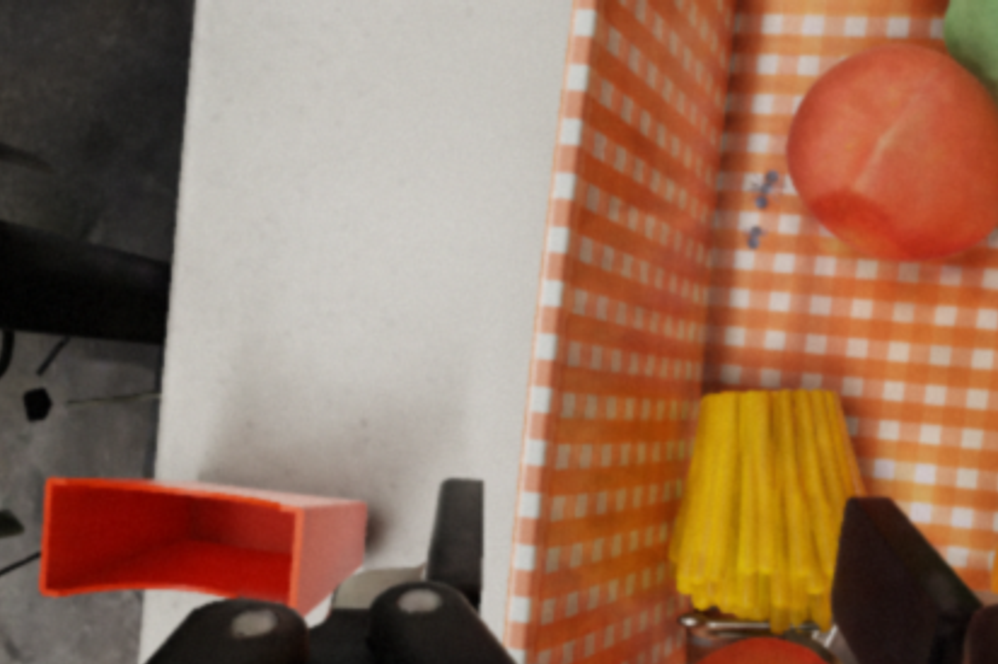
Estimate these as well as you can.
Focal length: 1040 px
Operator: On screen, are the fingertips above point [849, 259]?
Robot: no
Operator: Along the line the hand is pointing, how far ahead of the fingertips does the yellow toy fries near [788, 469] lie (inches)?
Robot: 3.5 in
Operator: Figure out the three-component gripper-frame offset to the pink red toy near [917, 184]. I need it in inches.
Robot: 2.7 in to the right, 1.8 in up and 3.3 in forward
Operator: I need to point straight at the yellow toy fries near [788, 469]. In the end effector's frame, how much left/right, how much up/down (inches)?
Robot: 1.9 in to the right and 1.0 in down
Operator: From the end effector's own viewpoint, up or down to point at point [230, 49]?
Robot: up
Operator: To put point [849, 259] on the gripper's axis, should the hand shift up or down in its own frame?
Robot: up
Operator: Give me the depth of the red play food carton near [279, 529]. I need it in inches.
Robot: 12.9 in
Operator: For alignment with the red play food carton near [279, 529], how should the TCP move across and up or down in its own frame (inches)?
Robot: 3.7 in to the left and 2.7 in down
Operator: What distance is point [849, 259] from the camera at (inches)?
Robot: 11.1 in
